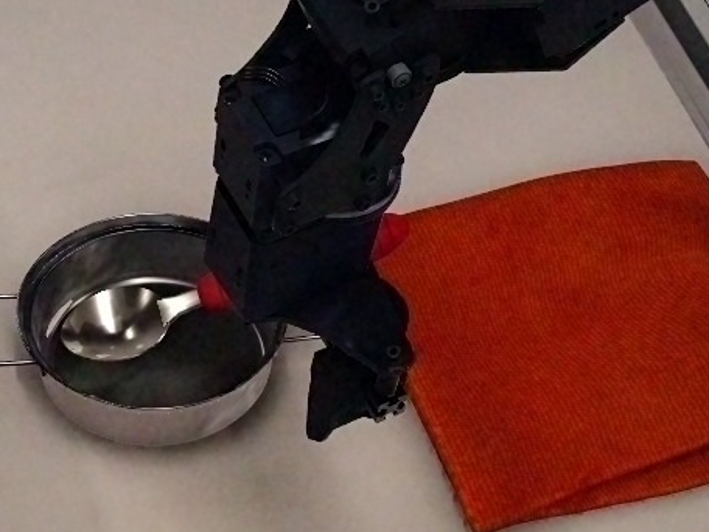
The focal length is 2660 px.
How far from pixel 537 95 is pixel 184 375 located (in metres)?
0.22

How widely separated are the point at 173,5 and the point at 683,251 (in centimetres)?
26.0

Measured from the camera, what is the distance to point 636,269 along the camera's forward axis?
1030 millimetres

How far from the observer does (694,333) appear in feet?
3.31

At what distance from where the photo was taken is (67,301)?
1.02 metres

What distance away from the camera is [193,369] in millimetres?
1004

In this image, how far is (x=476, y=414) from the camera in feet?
3.23

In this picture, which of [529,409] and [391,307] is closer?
[391,307]

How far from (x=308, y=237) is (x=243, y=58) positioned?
13.92 inches

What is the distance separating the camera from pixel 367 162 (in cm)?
75.8

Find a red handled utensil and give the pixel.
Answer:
[139,319]

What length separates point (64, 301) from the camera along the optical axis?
101.9 centimetres

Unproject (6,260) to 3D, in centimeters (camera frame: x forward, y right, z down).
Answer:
(104.2, -13.6, -0.2)

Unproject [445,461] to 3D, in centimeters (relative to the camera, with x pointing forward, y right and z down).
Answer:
(96.9, 3.3, 7.1)

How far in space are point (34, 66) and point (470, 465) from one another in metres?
0.28

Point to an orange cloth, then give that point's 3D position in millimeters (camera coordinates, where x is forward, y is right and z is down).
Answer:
(622,297), at (1021, 103, 12)

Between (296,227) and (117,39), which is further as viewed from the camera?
(117,39)

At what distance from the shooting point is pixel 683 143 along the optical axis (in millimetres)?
1103

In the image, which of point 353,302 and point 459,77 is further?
point 459,77
